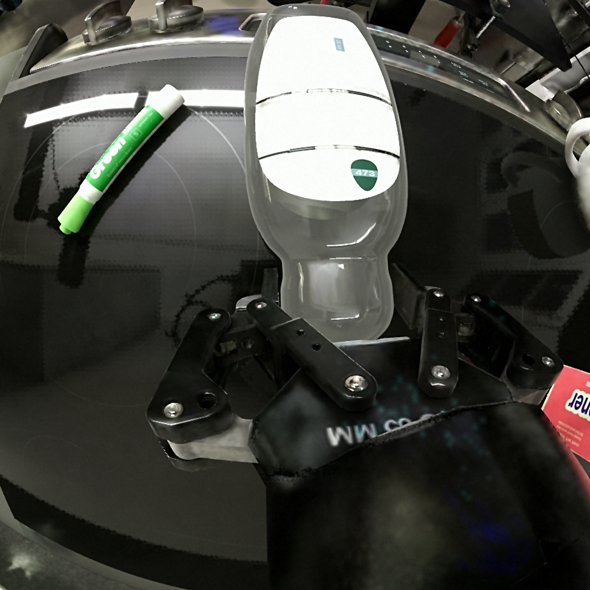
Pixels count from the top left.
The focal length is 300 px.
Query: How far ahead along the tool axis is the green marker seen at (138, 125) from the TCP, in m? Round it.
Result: 0.03 metres
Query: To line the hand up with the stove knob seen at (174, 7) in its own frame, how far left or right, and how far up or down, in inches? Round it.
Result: 5 inches to the left, 8 inches up
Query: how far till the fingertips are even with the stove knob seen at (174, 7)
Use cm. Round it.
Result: 10 centimetres
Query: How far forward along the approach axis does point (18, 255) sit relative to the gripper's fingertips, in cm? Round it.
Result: 2 centimetres
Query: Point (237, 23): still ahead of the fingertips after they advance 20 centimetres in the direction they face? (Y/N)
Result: N
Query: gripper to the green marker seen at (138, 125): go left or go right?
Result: left
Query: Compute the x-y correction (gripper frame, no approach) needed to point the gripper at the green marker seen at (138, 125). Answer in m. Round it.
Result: 0.12 metres to the left, 0.09 metres up
